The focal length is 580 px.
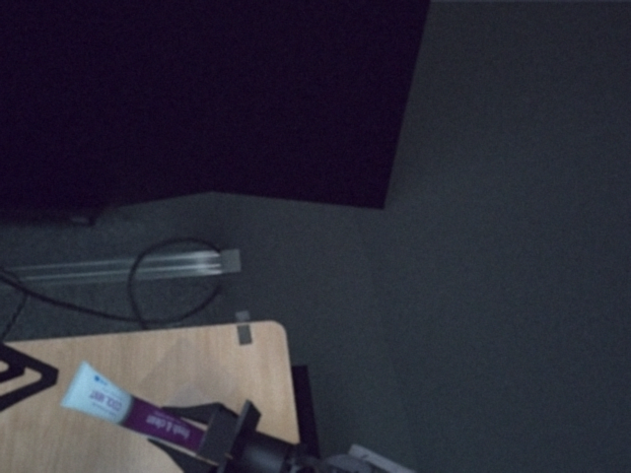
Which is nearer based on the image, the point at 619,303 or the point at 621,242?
the point at 619,303

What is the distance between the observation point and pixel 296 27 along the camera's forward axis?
1493 millimetres

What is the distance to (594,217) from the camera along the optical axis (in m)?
2.045

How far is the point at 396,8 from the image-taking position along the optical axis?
144.1 cm

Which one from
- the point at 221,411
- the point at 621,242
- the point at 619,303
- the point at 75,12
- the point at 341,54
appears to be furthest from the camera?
the point at 621,242

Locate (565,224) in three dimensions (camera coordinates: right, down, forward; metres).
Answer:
(0.862, -0.042, 2.012)

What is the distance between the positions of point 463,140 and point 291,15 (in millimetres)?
1041

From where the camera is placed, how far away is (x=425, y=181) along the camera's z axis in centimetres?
210.1

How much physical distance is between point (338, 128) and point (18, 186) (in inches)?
37.81

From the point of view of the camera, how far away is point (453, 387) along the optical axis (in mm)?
1577

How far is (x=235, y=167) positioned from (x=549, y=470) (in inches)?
49.01

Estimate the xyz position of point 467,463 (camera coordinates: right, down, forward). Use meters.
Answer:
(0.377, 0.563, 1.445)

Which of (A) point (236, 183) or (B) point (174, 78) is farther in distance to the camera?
(A) point (236, 183)

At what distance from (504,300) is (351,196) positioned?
23.05 inches

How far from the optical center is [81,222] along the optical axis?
1850 millimetres

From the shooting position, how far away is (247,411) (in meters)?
0.616

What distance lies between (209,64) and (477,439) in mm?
1218

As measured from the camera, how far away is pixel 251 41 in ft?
5.108

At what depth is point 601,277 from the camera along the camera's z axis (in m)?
1.868

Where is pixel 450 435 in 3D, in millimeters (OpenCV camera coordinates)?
(343, 507, 1490)

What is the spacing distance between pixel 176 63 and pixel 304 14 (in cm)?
38.3

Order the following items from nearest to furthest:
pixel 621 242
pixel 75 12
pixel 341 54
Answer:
pixel 75 12 < pixel 341 54 < pixel 621 242

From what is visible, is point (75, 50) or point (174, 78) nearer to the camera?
point (75, 50)
